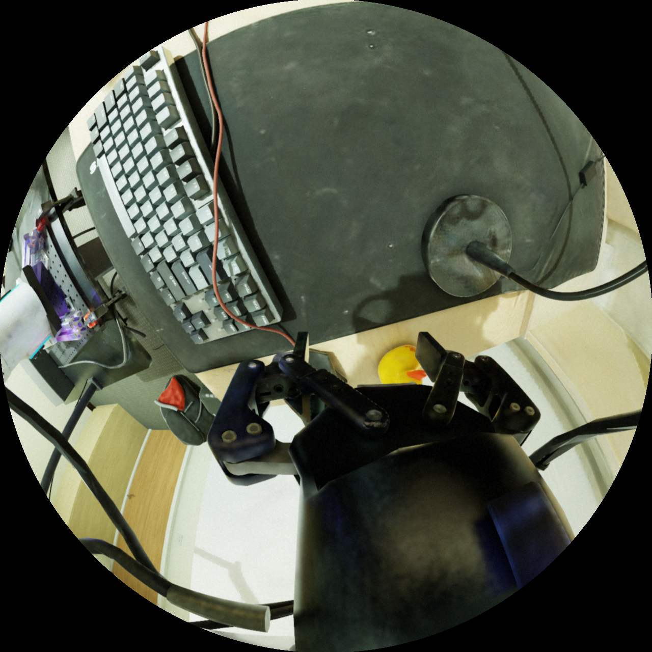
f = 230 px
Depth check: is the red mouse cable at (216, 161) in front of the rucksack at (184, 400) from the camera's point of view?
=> Yes
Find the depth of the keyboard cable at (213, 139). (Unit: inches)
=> 5.5
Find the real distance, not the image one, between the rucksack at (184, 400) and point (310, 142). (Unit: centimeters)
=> 169.5
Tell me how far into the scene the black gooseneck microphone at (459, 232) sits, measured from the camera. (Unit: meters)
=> 0.188
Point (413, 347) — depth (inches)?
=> 11.6
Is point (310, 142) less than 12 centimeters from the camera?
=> No
